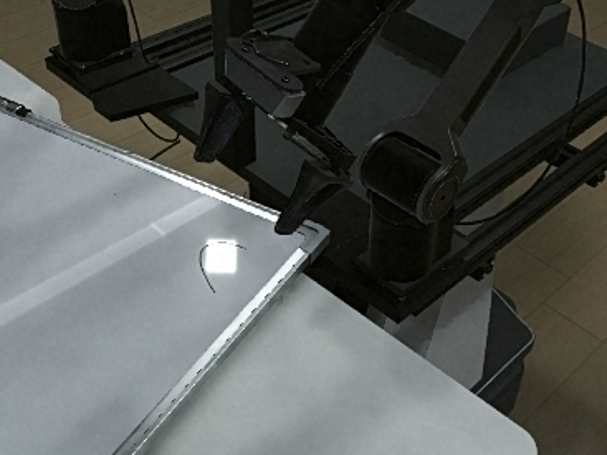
The distance between the lens and the whiteboard @ x=37, y=295 is 36.8 inches.
The direct distance between the surface at x=561, y=330 and the surface at x=161, y=214 works out to 47.4 inches.
In this photo, of the surface at x=121, y=321 and the surface at x=561, y=330, the more distant one is the surface at x=561, y=330.
The camera is separated from the surface at x=109, y=397 by 33.0 inches.
The difference in camera distance, the surface at x=161, y=214 minus the surface at x=45, y=392, is 7.4 inches.
